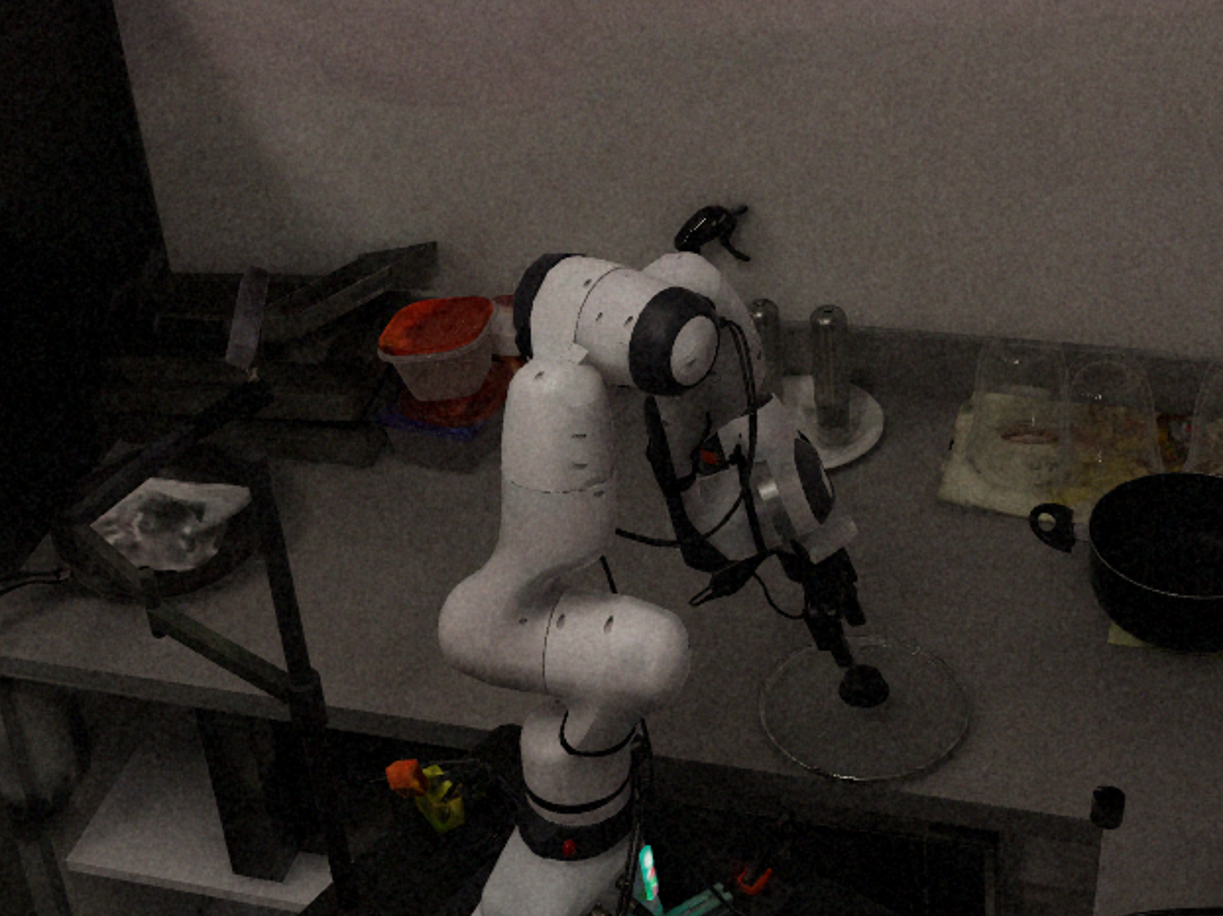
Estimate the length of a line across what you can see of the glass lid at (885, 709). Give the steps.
True span ≈ 24.6 cm
Opposite edges: (758, 709), (969, 709)
Span in pixels = 969 − 758 = 211 px
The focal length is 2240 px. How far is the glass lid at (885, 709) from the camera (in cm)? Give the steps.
Distance from the camera = focal length × true span ÷ span in pixels = 2240 × 24.6 ÷ 211 = 261.2 cm
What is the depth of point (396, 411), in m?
3.172
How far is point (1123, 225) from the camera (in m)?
2.993
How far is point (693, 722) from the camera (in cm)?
267.9
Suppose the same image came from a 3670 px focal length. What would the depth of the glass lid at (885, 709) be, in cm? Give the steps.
Distance from the camera = focal length × true span ÷ span in pixels = 3670 × 24.6 ÷ 211 = 427.9 cm
